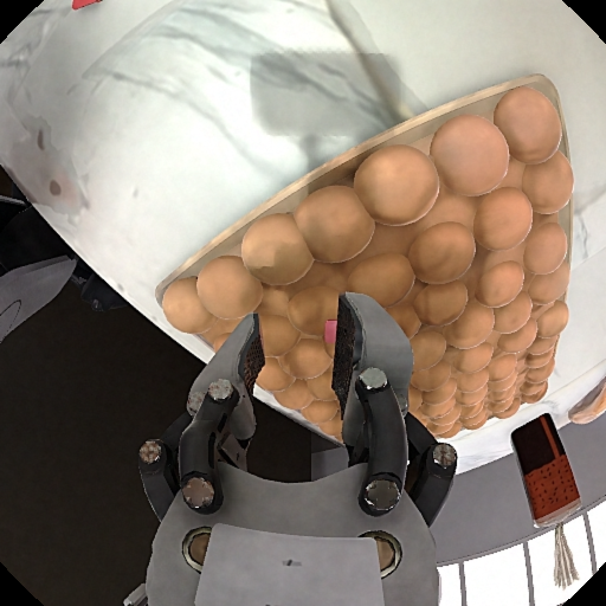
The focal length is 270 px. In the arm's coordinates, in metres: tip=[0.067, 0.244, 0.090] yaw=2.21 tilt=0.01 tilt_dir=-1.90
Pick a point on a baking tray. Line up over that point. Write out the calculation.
Baking tray: pixel (340, 172)
Going straight down, the gripper lands at: (300, 270)
Gap right in the image ~ 0.023 m
Gap up in the image ~ 0.053 m
Image right, in the arm's axes = (cos(yaw), sin(yaw)) = (cos(2.21), sin(2.21)) = (-0.597, 0.803)
Image up, in the arm's axes = (-sin(yaw), cos(yaw)) = (-0.803, -0.597)
Move = gap right * image right + gap up * image up = 0.023 * (-0.597, 0.803) + 0.053 * (-0.803, -0.597) = (-0.056, -0.013) m
Goal = tip + move = (0.067, 0.244) + (-0.056, -0.013) = (0.011, 0.231) m
Length of the move = sqrt((-0.056)**2 + (-0.013)**2) = 0.057 m
Lined up before the move (within 0.02 m)? 0.057 >= 0.02, so no
